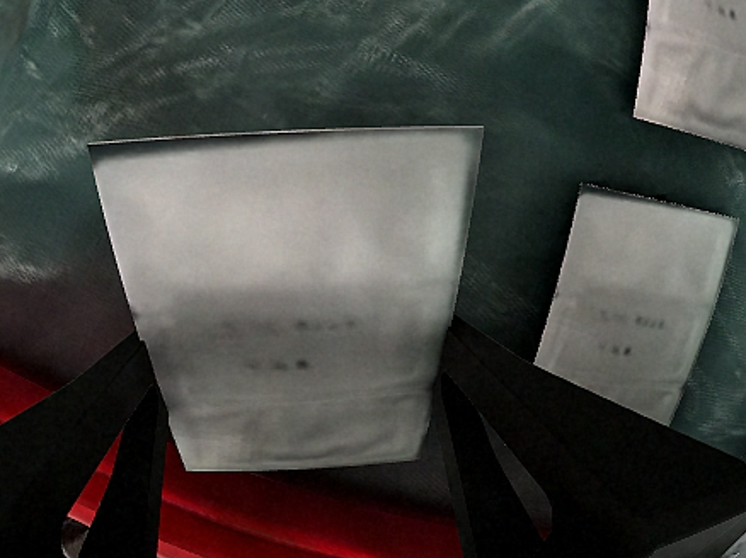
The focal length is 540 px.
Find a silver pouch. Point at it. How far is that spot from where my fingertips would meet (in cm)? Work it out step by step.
Where the fingertips would meet: pixel (296, 336), depth ≈ 11.5 cm
Silver pouch: pixel (312, 301), depth ≈ 9.3 cm
Ahead = object depth - fingertip depth = 9.3 - 11.5 = -2.2 cm
Right of the fingertips ≈ 0.4 cm
Down from the fingertips ≈ -1.1 cm
Distance = √(ahead² + right² + down²) = √((-2.2)² + 0.4² + (-1.1)²) = 2.5 cm
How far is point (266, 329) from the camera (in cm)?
9.6
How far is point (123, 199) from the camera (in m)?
0.080
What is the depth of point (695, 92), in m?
0.129
